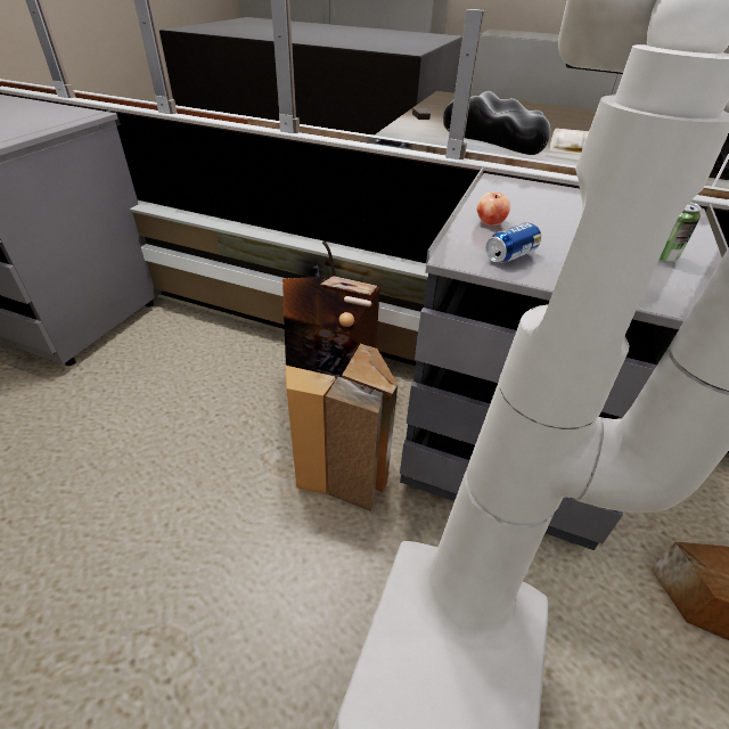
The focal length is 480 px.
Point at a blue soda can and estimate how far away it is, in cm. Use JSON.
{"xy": [496, 250], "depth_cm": 102.1}
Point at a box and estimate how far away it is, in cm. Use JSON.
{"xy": [355, 463], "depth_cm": 141.3}
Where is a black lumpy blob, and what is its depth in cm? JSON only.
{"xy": [485, 125], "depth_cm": 161.5}
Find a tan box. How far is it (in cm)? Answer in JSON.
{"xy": [368, 370], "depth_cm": 136.5}
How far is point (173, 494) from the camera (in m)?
1.564
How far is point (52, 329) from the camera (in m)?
1.859
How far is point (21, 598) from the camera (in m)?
1.303
